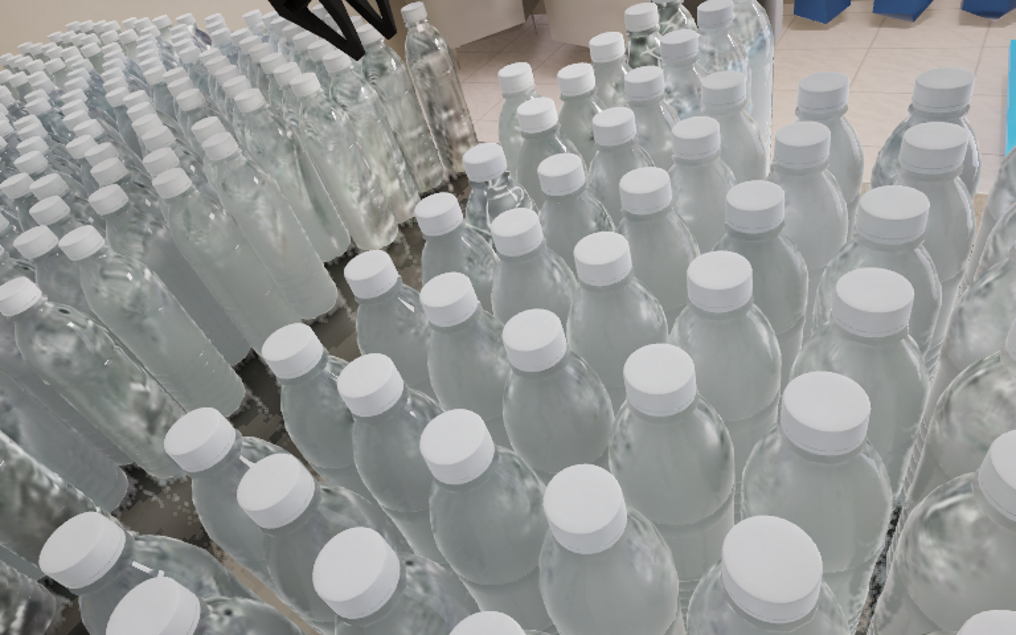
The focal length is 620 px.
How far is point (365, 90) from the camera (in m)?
0.697
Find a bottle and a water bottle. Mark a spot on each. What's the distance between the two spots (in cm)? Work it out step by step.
Bottle: pixel (589, 588), depth ≈ 22.7 cm
Water bottle: pixel (204, 236), depth ≈ 55.6 cm
Gap in the image plane ≈ 34.5 cm
Depth gap = 55.6 - 22.7 = 32.9 cm
Total distance = sqrt(gap in the image plane^2 + depth gap^2) = sqrt(34.5^2 + 32.9^2) = 47.7 cm
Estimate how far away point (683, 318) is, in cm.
30.8
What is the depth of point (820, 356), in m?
0.275
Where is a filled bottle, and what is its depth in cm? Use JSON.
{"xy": [126, 410], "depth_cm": 51.3}
